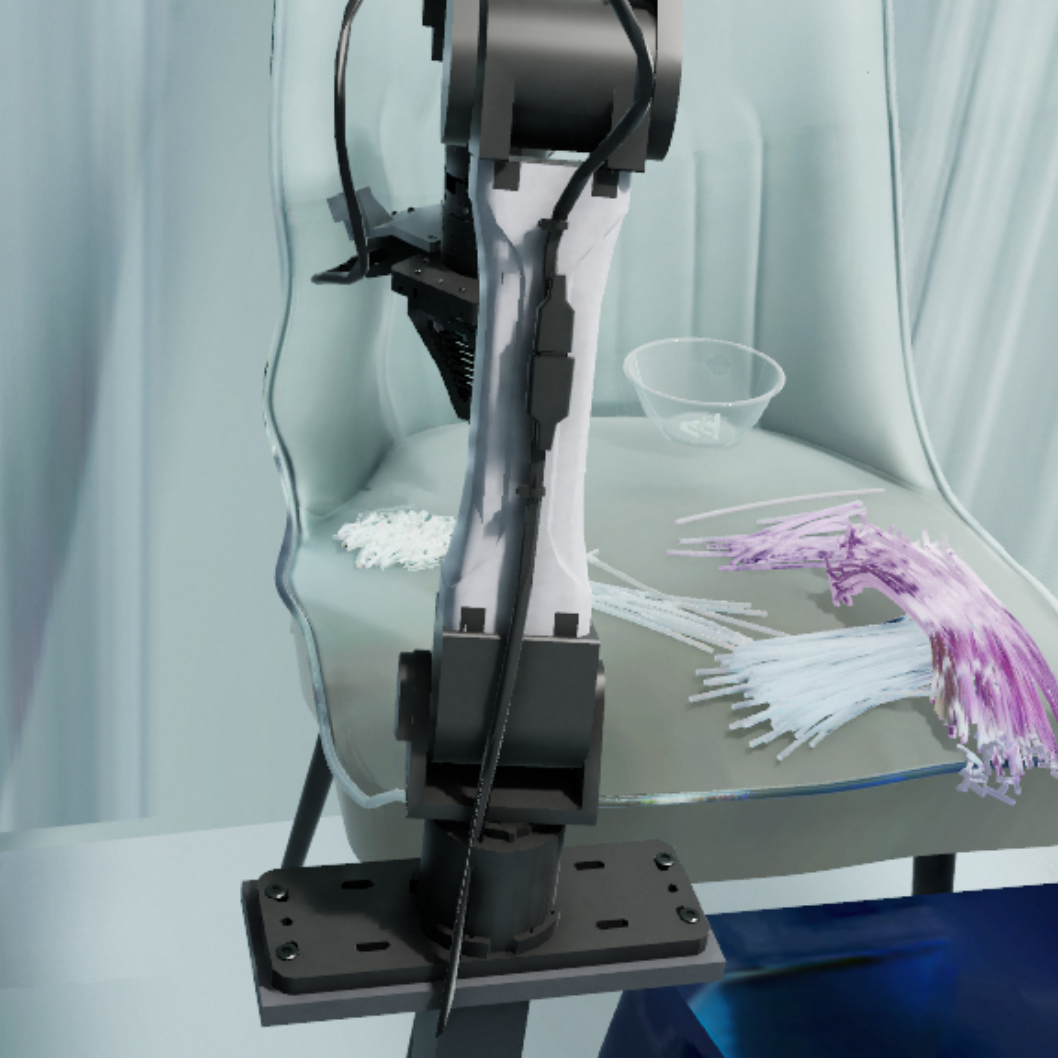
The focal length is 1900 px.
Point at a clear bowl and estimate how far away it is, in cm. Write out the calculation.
Location: (706, 412)
Opposite edges: (637, 393), (776, 393)
Size in pixels = 776 − 637 = 139 px
Physical size ≈ 9.2 cm
Depth = focal length × physical size / size in pixels = 1900 × 9.2 / 139 = 125.8 cm
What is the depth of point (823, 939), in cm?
103.2
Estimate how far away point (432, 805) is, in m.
0.81
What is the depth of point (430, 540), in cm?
111.1
